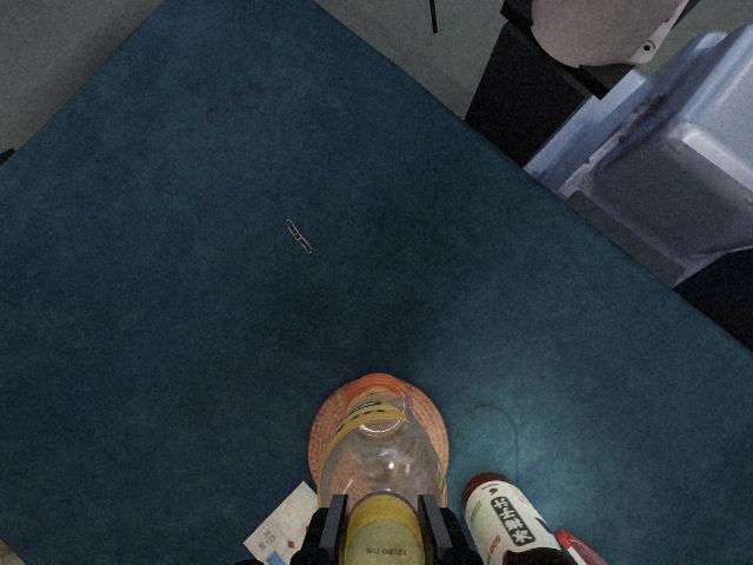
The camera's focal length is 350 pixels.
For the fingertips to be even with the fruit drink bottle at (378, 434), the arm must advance 3 centimeters.
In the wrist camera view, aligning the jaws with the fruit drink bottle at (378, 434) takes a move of 0 centimeters left and 3 centimeters up.
